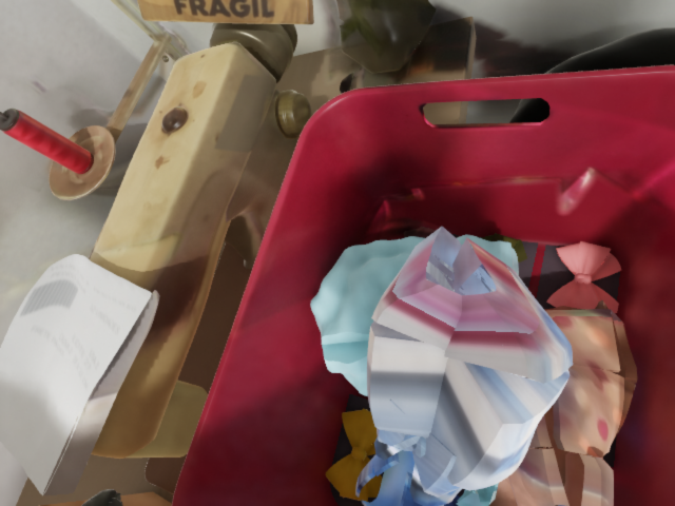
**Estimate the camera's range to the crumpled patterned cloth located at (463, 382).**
22 centimetres

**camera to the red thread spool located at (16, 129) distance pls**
51 centimetres

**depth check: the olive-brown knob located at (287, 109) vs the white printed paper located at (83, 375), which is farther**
the olive-brown knob

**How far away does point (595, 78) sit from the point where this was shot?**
26 centimetres

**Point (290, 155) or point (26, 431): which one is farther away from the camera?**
point (290, 155)

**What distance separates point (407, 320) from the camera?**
23 centimetres

